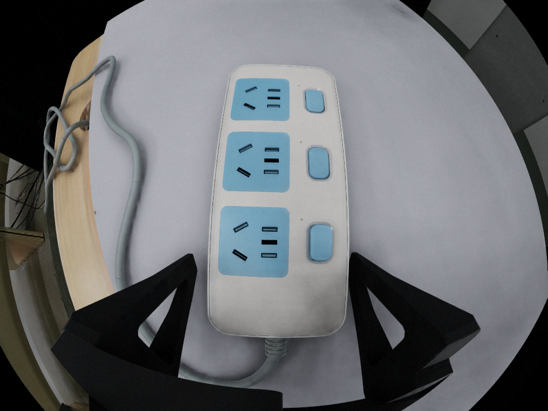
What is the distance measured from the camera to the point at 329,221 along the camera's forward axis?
103 millimetres

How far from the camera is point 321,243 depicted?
97 mm

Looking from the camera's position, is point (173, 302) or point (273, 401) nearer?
point (273, 401)

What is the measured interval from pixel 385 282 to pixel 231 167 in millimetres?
90

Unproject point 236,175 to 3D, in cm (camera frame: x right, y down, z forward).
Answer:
(-1.9, -1.5, 10.7)

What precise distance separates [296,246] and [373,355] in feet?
0.223

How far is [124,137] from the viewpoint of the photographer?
0.428 ft

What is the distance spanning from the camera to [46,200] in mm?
171

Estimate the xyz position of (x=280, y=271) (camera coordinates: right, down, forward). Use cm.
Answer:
(0.3, 3.2, 9.9)

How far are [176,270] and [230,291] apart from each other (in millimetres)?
28

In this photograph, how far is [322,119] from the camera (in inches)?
4.49

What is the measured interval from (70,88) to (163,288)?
307mm

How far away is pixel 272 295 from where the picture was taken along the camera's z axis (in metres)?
0.096

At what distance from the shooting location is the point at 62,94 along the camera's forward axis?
68.3 cm

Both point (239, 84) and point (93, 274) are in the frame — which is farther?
point (93, 274)

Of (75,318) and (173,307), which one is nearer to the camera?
(75,318)

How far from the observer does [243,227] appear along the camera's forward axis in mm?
104

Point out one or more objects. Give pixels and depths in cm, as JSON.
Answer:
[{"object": "white power strip", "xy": [256, 265], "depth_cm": 9.9}]
